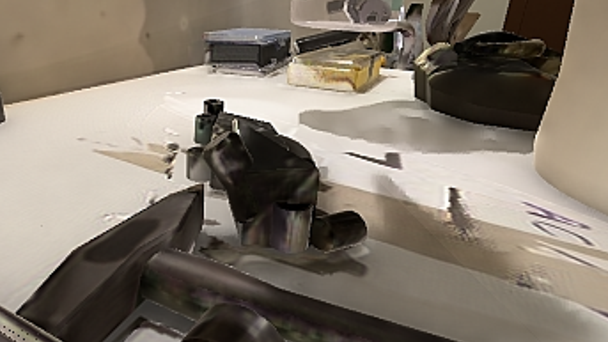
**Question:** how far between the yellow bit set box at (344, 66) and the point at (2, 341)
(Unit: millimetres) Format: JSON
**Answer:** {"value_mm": 428}

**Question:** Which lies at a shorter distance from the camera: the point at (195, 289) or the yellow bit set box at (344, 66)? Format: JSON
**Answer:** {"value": "point at (195, 289)"}

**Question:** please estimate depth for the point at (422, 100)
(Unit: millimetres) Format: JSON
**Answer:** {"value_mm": 457}

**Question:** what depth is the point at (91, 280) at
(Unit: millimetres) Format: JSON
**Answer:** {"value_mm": 102}

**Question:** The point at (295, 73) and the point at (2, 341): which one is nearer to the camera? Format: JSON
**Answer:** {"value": "point at (2, 341)"}

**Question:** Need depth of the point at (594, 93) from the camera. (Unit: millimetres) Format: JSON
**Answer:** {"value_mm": 236}

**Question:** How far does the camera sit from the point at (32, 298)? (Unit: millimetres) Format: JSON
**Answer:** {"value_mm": 95}

